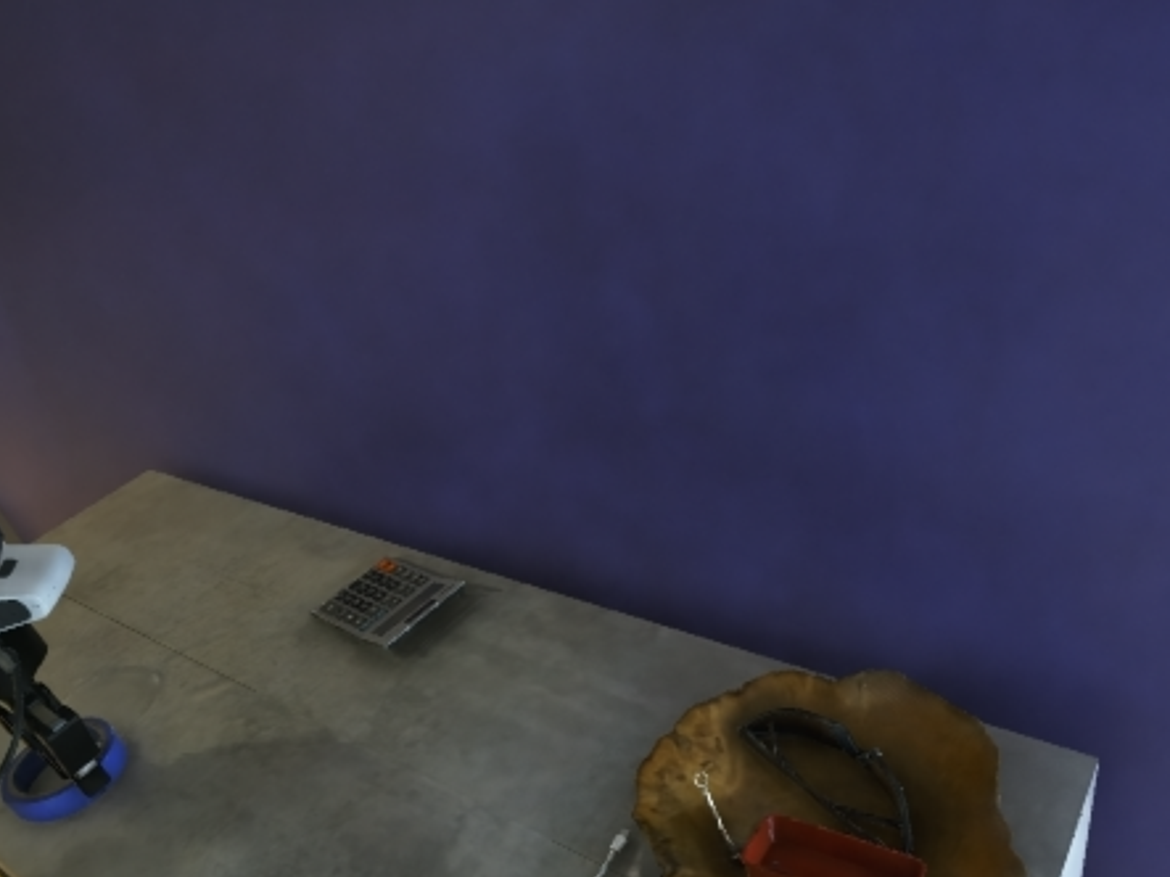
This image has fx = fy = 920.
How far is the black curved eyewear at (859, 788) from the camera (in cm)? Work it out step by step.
Real span: about 11.7 cm
Opposite edges: (769, 710), (911, 832)
Apparent span = sqrt((911 - 769)^2 + (832 - 710)^2) = 187 px
Depth = focal length * real span / apparent span = 920 * 11.7 / 187 = 57.6 cm
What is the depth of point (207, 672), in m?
0.89
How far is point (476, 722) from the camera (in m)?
0.76
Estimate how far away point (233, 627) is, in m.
0.94
